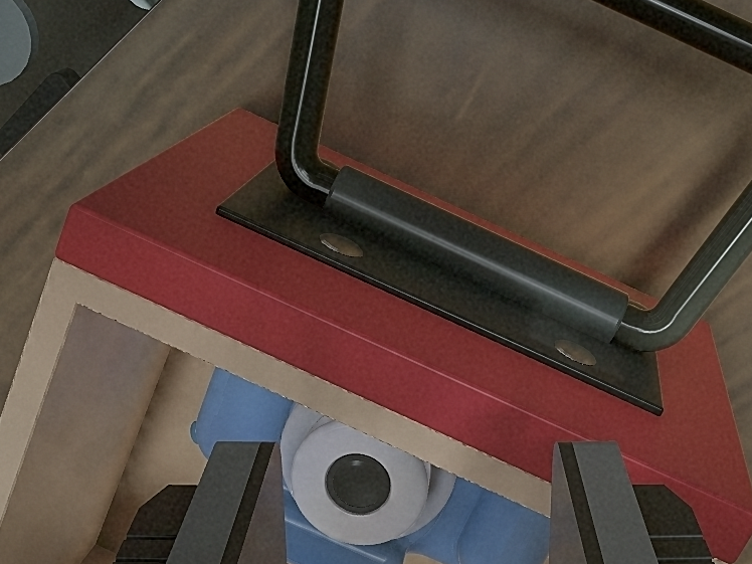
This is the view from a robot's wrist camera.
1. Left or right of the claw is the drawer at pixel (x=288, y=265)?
left
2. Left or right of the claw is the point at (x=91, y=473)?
left
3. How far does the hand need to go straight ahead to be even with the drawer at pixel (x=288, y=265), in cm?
6.6 centimetres
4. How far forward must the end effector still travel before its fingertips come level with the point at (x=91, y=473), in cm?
10.9 centimetres
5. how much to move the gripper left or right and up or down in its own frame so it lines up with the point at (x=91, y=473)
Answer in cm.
left 7.0 centimetres, down 5.2 centimetres
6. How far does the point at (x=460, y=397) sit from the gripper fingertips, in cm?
4.9 centimetres
